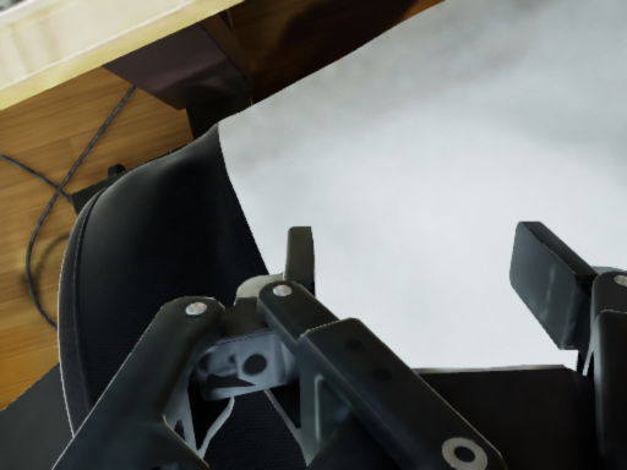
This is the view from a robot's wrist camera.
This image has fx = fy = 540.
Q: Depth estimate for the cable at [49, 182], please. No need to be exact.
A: The z-distance from the camera to the cable at [49, 182] is 109 cm.
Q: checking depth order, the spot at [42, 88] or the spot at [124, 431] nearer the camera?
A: Comparing how far the spot at [42, 88] and the spot at [124, 431] are from the camera, the nearer is the spot at [124, 431].
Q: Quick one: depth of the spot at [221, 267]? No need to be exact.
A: The spot at [221, 267] appears at a camera distance of 28 cm.
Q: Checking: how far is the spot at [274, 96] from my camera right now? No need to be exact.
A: Looking through the camera, the spot at [274, 96] is about 36 cm away.
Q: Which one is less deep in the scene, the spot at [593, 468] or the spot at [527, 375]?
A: Of the spot at [593, 468] and the spot at [527, 375], the camera is closer to the spot at [593, 468].
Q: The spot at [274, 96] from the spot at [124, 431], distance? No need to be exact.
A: The distance of the spot at [274, 96] from the spot at [124, 431] is about 30 cm.
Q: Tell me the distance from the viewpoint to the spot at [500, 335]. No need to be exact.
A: The spot at [500, 335] sits 25 cm from the camera.
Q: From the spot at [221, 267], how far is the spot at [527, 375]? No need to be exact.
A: The Euclidean distance from the spot at [221, 267] to the spot at [527, 375] measures 21 cm.
